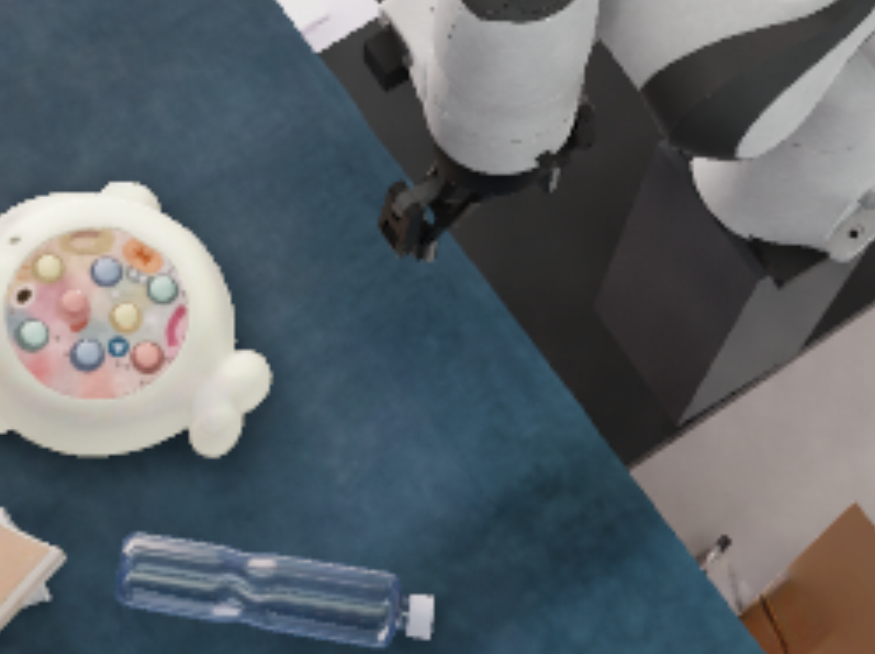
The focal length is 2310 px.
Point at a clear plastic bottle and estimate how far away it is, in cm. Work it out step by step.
Pixel: (169, 575)
Edge pixels: (119, 566), (409, 614)
Size in the image = √((409 - 119)² + (614 - 566)²) = 294 px
True size ≈ 21.4 cm
Depth = focal length × true size / size in the image = 2310 × 21.4 / 294 = 168.1 cm
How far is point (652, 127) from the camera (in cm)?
246.8
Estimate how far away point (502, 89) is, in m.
1.231
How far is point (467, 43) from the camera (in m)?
1.207
